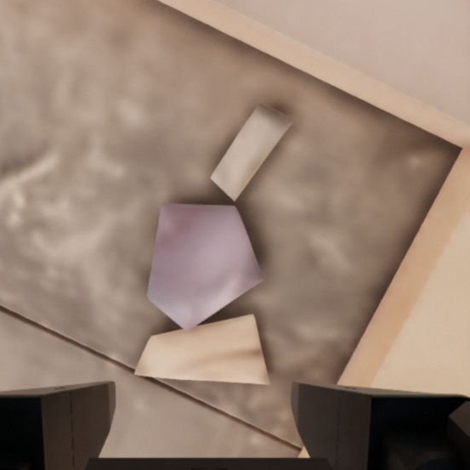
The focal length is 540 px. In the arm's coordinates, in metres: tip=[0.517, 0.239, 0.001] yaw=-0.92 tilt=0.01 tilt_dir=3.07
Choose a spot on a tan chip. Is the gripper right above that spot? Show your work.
Tan chip: at (203, 361)
Spot straight below the gripper: (203, 368)
Error right in the image ~ 0.000 m
Error up in the image ~ 0.003 m
Image right, in the arm's axes = (cos(yaw), sin(yaw)) = (cos(-0.92), sin(-0.92)) = (0.606, -0.796)
Image up, in the arm's axes = (-sin(yaw), cos(yaw)) = (0.796, 0.606)
Move = error right * image right + error up * image up = 0.000 * (0.606, -0.796) + 0.003 * (0.796, 0.606) = (0.002, 0.002) m
New position = tip + move = (0.517, 0.239) + (0.002, 0.002) = (0.519, 0.241) m
Distance to move = sqrt(0.002**2 + 0.002**2) = 0.003 m
Lined up (within 0.02 m)? 0.003 < 0.02, so yes
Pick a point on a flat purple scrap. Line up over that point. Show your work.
Flat purple scrap: at (195, 251)
Spot straight below the gripper: (203, 368)
Error right in the image ~ -0.004 m
Error up in the image ~ 0.051 m
Image right, in the arm's axes = (cos(yaw), sin(yaw)) = (cos(-0.92), sin(-0.92)) = (0.606, -0.796)
Image up, in the arm's axes = (-sin(yaw), cos(yaw)) = (0.796, 0.606)
Move = error right * image right + error up * image up = -0.004 * (0.606, -0.796) + 0.051 * (0.796, 0.606) = (0.038, 0.034) m
New position = tip + move = (0.517, 0.239) + (0.038, 0.034) = (0.555, 0.273) m
Distance to move = sqrt(0.038**2 + 0.034**2) = 0.051 m
Lined up to begin with (within 0.02 m)? 0.051 >= 0.02, so no
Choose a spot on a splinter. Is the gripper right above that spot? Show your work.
Splinter: at (249, 156)
Spot straight below the gripper: (203, 368)
Error right in the image ~ 0.017 m
Error up in the image ~ 0.089 m
Image right, in the arm's axes = (cos(yaw), sin(yaw)) = (cos(-0.92), sin(-0.92)) = (0.606, -0.796)
Image up, in the arm's axes = (-sin(yaw), cos(yaw)) = (0.796, 0.606)
Move = error right * image right + error up * image up = 0.017 * (0.606, -0.796) + 0.089 * (0.796, 0.606) = (0.081, 0.040) m
New position = tip + move = (0.517, 0.239) + (0.081, 0.040) = (0.598, 0.279) m
Distance to move = sqrt(0.081**2 + 0.040**2) = 0.090 m
Lined up (within 0.02 m)? 0.090 >= 0.02, so no
